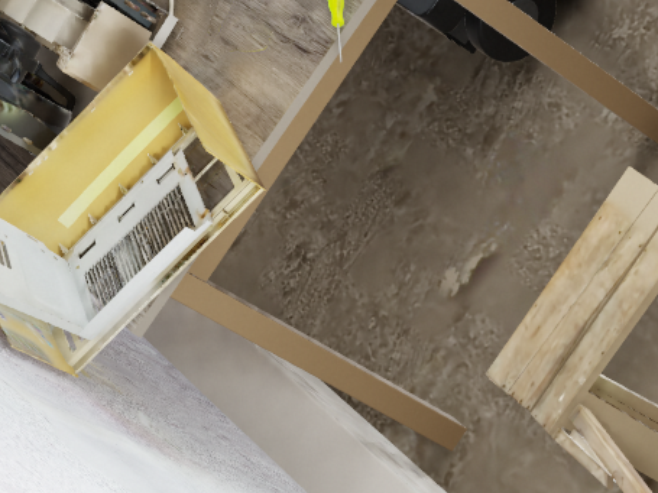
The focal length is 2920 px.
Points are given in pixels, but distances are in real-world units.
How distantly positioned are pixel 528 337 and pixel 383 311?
2.790ft

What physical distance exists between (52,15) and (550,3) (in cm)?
100.4

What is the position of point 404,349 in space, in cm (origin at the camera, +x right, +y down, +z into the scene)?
(13.5, 18.4, 524.6)

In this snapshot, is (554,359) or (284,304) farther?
(284,304)

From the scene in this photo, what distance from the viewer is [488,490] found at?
196.22 inches

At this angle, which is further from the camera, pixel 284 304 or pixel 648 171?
pixel 284 304

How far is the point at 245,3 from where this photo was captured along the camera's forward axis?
4.69 metres

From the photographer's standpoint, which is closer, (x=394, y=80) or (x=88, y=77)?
(x=88, y=77)

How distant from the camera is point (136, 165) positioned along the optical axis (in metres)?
4.68

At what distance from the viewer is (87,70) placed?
15.450 ft

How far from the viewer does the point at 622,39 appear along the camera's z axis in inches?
204.25

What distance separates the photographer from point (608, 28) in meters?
5.22

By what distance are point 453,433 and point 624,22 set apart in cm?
79.9

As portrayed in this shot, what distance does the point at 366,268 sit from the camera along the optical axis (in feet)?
17.69

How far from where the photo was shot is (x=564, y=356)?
4428mm

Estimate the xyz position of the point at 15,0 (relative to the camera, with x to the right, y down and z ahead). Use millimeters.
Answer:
(-508, -398, 4717)

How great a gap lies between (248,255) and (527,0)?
31.34 inches
